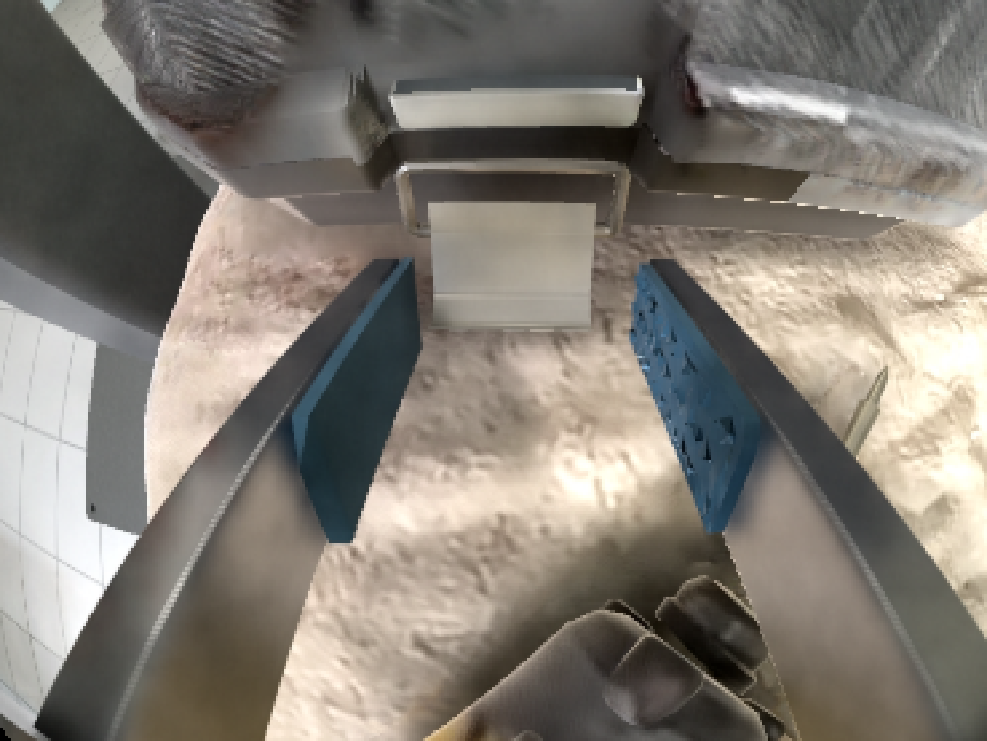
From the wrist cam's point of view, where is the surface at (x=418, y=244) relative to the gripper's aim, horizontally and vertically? 1.0 inches left; 0.2 inches up
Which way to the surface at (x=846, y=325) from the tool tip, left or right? right
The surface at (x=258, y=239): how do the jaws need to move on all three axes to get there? 2.9 inches left; 0.4 inches up; 1.0 inches forward
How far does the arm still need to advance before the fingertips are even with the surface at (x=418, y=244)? around 1.0 inches
